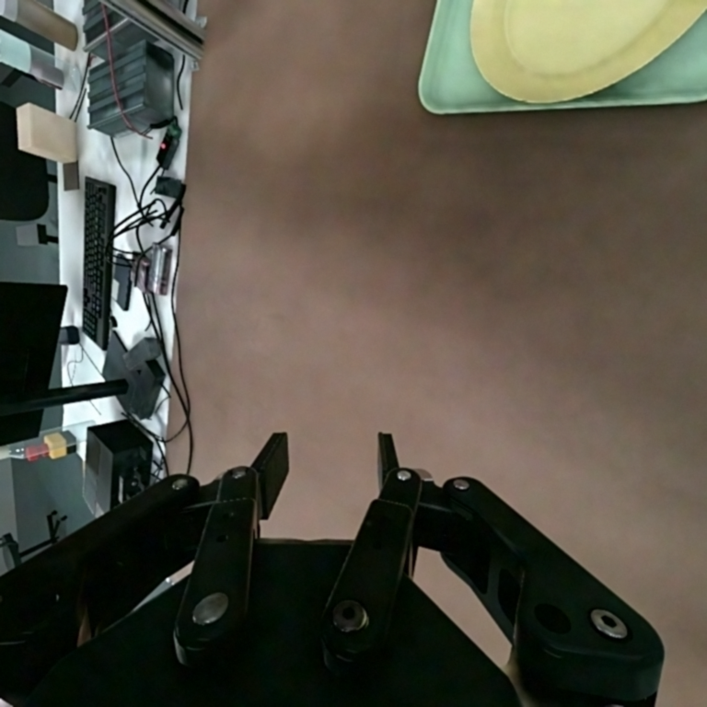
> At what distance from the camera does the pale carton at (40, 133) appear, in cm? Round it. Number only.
80
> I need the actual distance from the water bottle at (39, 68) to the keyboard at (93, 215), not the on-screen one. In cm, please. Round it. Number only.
34
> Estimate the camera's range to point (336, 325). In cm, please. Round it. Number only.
46
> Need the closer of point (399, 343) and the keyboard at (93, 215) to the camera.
point (399, 343)
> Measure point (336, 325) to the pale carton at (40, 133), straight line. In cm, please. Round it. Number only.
98
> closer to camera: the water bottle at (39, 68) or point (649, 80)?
point (649, 80)
